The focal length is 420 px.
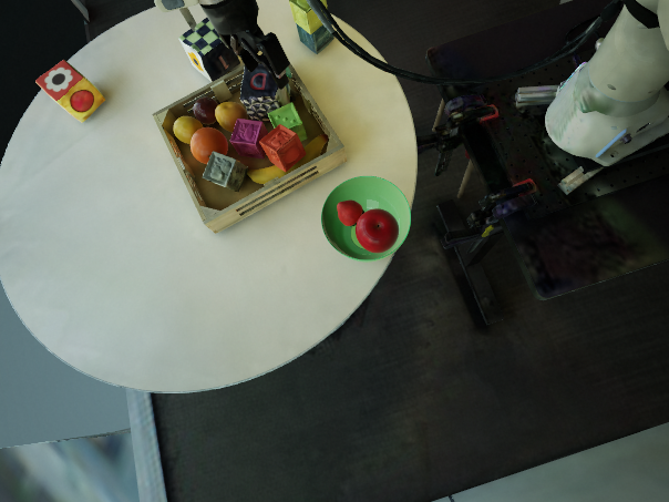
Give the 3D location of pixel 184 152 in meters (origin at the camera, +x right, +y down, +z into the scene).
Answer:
(-0.315, -0.208, 0.877)

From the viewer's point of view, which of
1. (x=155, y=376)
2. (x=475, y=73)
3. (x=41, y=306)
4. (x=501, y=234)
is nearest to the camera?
(x=155, y=376)

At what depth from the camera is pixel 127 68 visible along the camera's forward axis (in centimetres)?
97.1

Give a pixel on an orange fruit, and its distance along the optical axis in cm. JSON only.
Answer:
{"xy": [203, 140], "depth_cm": 79.9}

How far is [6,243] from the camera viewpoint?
87.3cm

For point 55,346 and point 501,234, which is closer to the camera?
point 55,346

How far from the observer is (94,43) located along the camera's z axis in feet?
3.299

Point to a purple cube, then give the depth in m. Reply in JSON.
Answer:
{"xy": [244, 143], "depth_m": 0.803}

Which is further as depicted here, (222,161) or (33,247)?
(33,247)

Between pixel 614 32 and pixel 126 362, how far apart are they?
947 millimetres

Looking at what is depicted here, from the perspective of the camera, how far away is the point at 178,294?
793mm

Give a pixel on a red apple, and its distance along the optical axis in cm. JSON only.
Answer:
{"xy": [382, 226], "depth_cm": 70.1}

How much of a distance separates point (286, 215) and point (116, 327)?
38.3 cm

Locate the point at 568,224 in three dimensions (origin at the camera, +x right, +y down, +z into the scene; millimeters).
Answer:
(441, -50, 778)

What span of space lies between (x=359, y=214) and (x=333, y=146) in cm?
14.5

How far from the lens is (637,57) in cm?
56.4

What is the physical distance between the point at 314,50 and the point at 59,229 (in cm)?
66.0

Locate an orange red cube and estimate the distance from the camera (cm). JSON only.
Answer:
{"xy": [275, 142], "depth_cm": 75.9}

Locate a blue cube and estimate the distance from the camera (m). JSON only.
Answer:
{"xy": [320, 41], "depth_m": 0.899}

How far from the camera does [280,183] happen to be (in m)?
0.778

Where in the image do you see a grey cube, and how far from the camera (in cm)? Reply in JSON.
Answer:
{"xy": [229, 173], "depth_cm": 78.3}

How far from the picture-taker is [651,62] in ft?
1.837

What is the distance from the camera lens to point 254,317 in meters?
0.762
